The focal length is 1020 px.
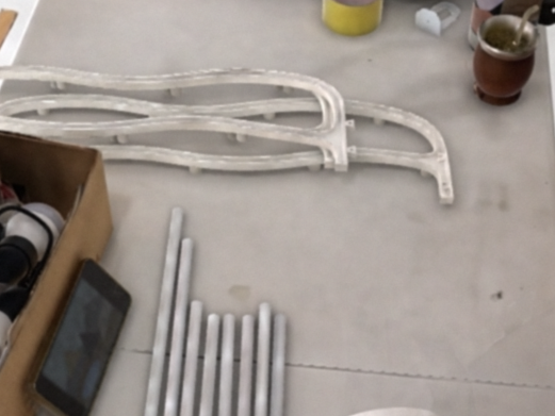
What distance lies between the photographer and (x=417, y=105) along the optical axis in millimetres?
1347

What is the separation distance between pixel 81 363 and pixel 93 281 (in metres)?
0.092

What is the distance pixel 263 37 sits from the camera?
4.724 ft

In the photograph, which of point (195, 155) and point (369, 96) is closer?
point (195, 155)

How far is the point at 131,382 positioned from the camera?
1056mm

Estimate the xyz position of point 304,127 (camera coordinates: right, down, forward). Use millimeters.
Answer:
(34, -104, 1318)

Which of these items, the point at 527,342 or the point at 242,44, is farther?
the point at 242,44

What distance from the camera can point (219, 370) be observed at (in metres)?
1.066

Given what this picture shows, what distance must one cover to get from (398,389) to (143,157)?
43.2 cm

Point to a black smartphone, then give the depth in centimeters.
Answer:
[81, 376], 102.9 centimeters

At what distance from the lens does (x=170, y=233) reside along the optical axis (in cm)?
118.0

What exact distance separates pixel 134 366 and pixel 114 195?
24.9 centimetres

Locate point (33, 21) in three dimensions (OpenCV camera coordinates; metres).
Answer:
(-0.341, -0.261, 1.459)

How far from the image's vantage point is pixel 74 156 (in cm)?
111.8

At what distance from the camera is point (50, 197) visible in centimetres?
117.5

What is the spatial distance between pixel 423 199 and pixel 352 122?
5.07 inches

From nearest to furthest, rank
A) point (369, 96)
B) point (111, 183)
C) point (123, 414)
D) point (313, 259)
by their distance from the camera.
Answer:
point (123, 414)
point (313, 259)
point (111, 183)
point (369, 96)

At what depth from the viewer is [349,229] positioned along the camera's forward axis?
1200 mm
